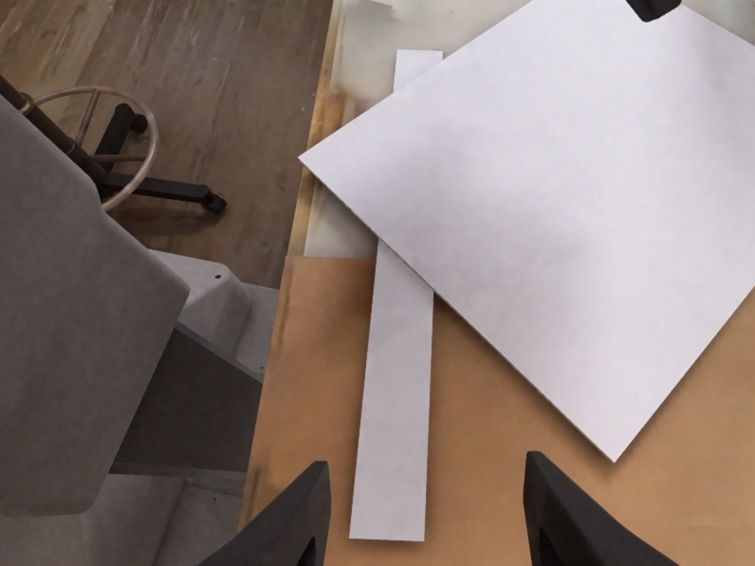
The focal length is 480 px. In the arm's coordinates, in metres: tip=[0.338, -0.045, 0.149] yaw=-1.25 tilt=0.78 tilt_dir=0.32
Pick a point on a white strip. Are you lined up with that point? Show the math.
White strip: at (404, 475)
Where the gripper would land if lowered vertically: (426, 482)
Gap right in the picture ≈ -0.007 m
Gap up in the picture ≈ 0.002 m
Picture right, in the arm's axes = (cos(yaw), sin(yaw)) = (cos(-1.25), sin(-1.25)) = (0.315, -0.949)
Picture up, in the arm's axes = (-sin(yaw), cos(yaw)) = (0.949, 0.315)
Move = gap right * picture right + gap up * picture up = -0.007 * (0.315, -0.949) + 0.002 * (0.949, 0.315) = (0.000, 0.007) m
Goal = tip + move = (0.338, -0.045) + (0.000, 0.007) = (0.338, -0.038) m
Distance to move = sqrt(0.000^2 + 0.007^2) = 0.007 m
Lined up (within 0.02 m)? 0.007 < 0.02, so yes
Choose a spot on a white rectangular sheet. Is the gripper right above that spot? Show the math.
White rectangular sheet: at (580, 275)
Where the gripper would land if lowered vertically: (426, 482)
Gap right in the picture ≈ 0.061 m
Gap up in the picture ≈ 0.075 m
Picture right, in the arm's axes = (cos(yaw), sin(yaw)) = (cos(-1.25), sin(-1.25)) = (0.315, -0.949)
Picture up, in the arm's axes = (-sin(yaw), cos(yaw)) = (0.949, 0.315)
Move = gap right * picture right + gap up * picture up = 0.061 * (0.315, -0.949) + 0.075 * (0.949, 0.315) = (0.090, -0.034) m
Goal = tip + move = (0.338, -0.045) + (0.090, -0.034) = (0.428, -0.079) m
Distance to move = sqrt(0.090^2 + (-0.034)^2) = 0.096 m
Lined up (within 0.02 m)? 0.096 >= 0.02, so no
